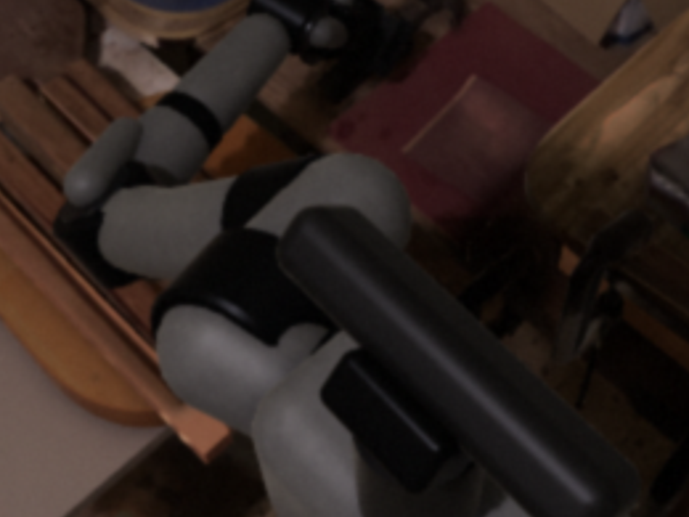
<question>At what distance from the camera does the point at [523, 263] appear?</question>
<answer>44.4 inches</answer>
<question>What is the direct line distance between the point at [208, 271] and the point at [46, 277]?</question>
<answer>21.4 inches</answer>
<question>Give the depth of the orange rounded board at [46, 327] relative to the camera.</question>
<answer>45.5 inches</answer>
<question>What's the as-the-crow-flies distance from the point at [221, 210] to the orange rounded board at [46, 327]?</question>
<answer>17.7 inches</answer>
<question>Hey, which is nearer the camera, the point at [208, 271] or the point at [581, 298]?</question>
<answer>the point at [208, 271]</answer>
